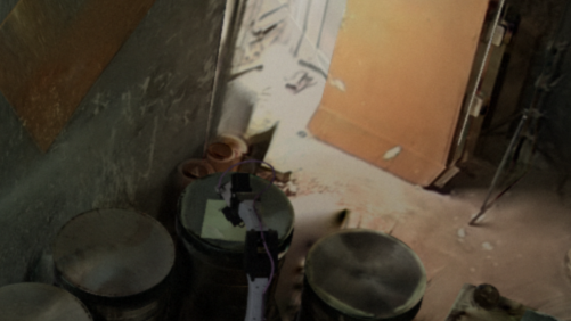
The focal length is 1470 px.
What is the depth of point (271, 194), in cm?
488.7
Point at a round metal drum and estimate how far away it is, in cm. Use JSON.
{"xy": [98, 249], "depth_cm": 462.8}
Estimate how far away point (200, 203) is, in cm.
482.4
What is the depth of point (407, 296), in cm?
460.0
